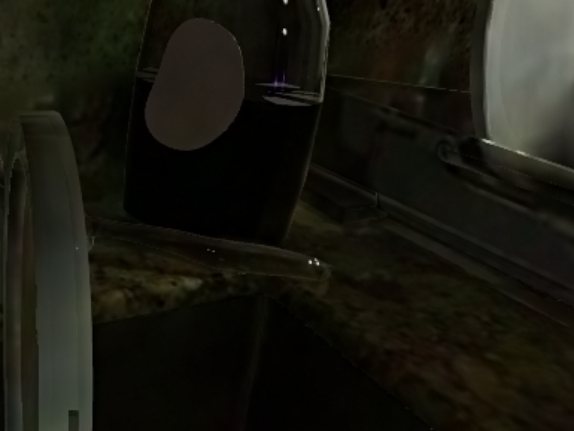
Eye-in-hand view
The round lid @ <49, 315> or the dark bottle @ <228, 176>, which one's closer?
round lid
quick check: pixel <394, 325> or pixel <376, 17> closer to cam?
pixel <394, 325>
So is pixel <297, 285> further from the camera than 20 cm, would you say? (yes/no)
Yes
